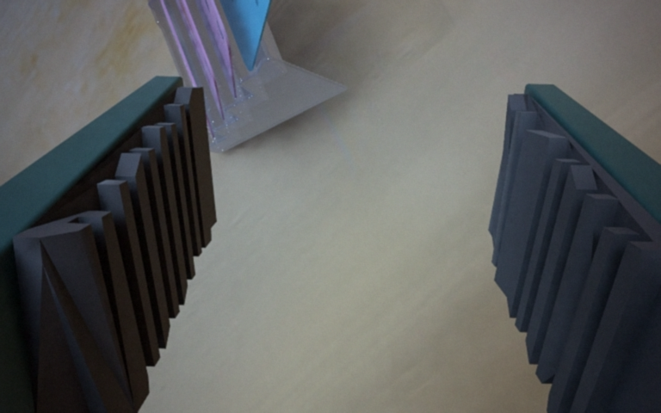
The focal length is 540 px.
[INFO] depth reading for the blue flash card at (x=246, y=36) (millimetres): 239
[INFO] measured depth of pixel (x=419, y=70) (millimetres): 309
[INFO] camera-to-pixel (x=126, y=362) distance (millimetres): 52
